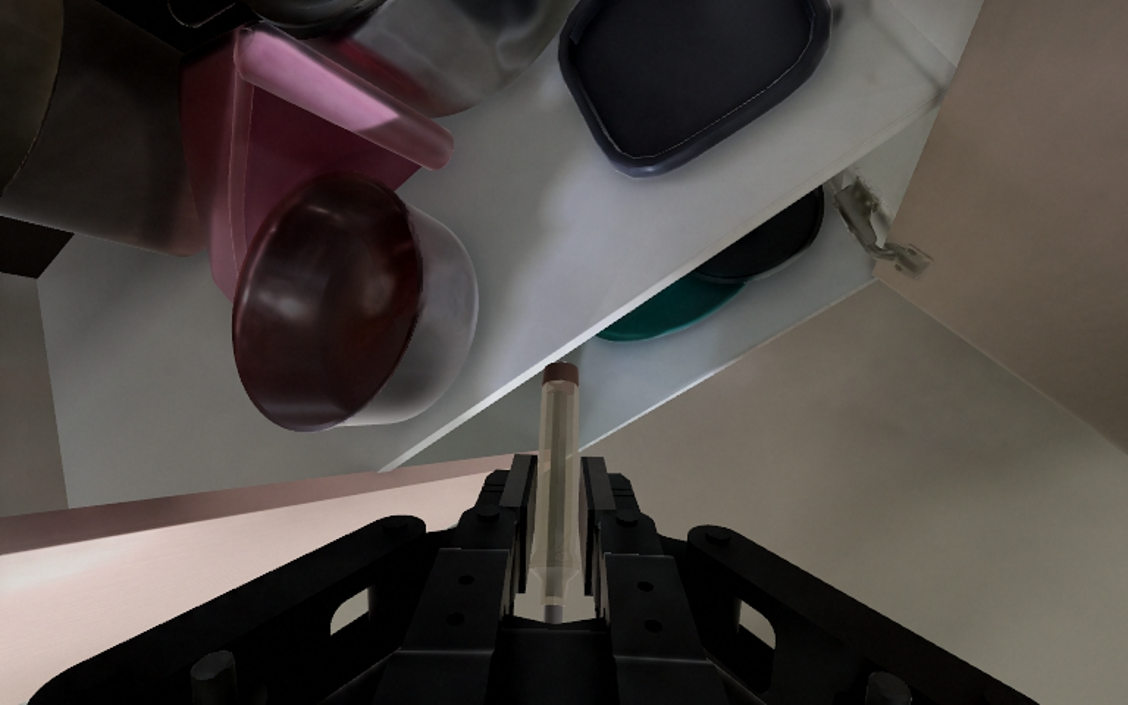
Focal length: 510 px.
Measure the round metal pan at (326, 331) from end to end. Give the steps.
True span ≈ 15.2 cm
Opposite edges: (355, 172), (355, 425)
Span in the image = 425 − 172 = 253 px
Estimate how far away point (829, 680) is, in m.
0.08
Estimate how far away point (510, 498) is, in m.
0.12
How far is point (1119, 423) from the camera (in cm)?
37.7
